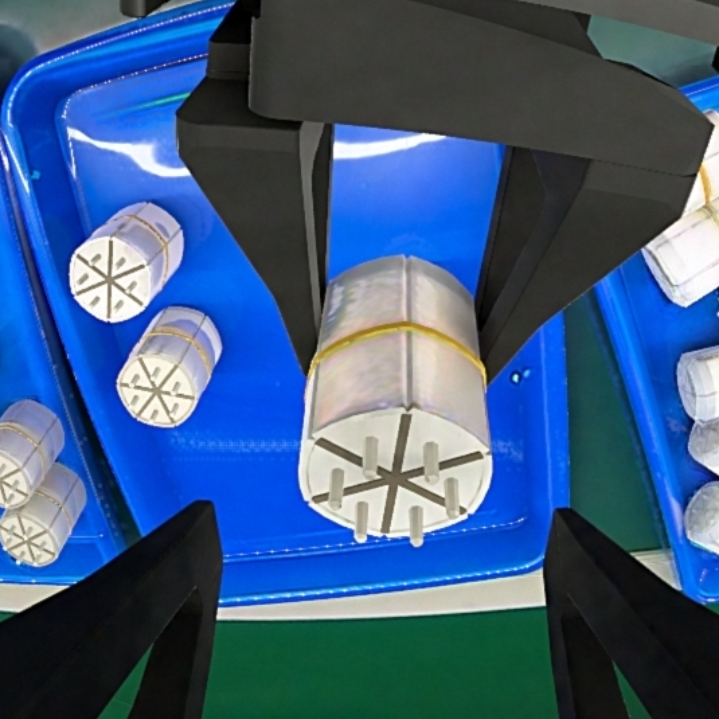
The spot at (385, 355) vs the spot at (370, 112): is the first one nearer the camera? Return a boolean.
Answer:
false
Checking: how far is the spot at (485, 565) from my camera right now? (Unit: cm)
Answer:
41.1 cm
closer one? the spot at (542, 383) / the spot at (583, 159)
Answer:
the spot at (583, 159)
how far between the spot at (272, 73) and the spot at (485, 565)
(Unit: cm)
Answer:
36.8 cm
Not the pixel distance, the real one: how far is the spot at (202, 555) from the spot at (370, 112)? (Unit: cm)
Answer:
7.0 cm
